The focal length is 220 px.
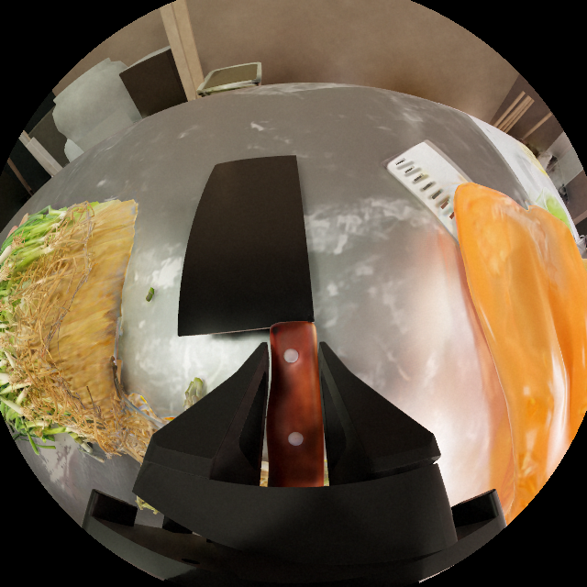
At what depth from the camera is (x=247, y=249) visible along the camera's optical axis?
0.142m

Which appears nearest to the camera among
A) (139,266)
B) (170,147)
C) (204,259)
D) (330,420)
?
(330,420)

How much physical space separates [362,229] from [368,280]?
4.4 centimetres

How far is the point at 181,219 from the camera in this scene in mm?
175

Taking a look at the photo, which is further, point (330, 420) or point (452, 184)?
point (452, 184)

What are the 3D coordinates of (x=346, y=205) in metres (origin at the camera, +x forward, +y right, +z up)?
(0.175, 0.046, 0.076)

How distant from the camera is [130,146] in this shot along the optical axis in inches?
8.79

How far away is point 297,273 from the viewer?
0.134 m

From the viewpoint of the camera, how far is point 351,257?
162 millimetres

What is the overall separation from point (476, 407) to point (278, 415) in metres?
0.178

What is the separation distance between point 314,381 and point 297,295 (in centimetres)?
5.0

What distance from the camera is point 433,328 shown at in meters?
0.146

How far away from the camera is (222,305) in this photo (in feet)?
0.415

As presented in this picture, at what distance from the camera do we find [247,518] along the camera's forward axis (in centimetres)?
2.5

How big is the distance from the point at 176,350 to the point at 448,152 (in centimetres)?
39.3

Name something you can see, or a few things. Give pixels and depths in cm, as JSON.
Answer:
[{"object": "cleaver", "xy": [266, 264], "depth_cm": 13.7}, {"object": "white slotted slab", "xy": [437, 177], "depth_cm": 18.4}]

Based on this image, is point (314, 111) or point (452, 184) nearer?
point (452, 184)

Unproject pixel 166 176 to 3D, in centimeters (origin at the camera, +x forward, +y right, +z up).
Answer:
(19.3, -14.5, 13.3)
